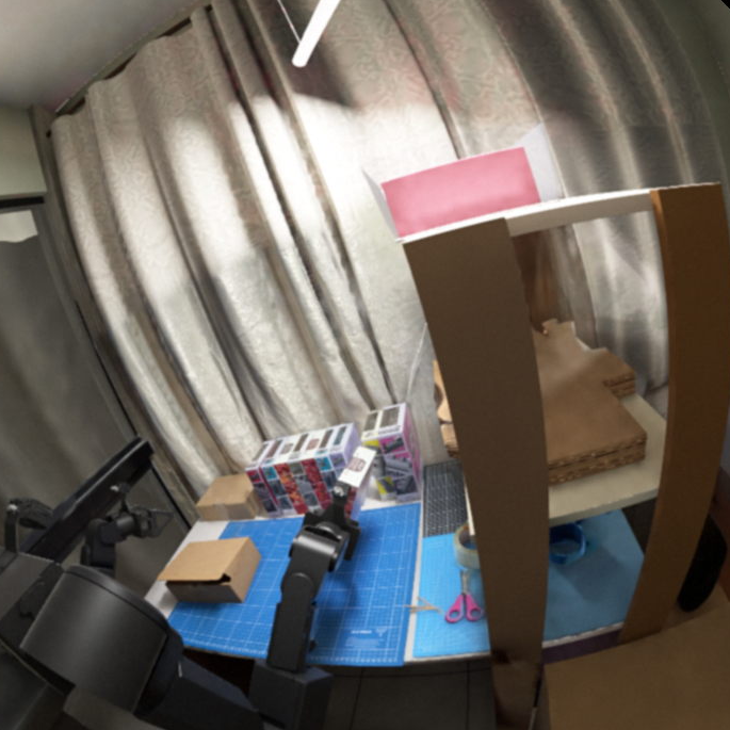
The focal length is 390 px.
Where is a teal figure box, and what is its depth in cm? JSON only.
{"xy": [324, 467], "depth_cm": 97.4}
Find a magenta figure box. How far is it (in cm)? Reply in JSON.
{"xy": [396, 435], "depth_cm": 87.7}
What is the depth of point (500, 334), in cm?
28.7
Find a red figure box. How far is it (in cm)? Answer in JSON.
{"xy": [311, 468], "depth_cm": 98.3}
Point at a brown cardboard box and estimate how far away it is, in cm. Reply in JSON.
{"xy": [216, 574], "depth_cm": 77.2}
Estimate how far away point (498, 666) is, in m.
0.49
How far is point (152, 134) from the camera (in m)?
0.83
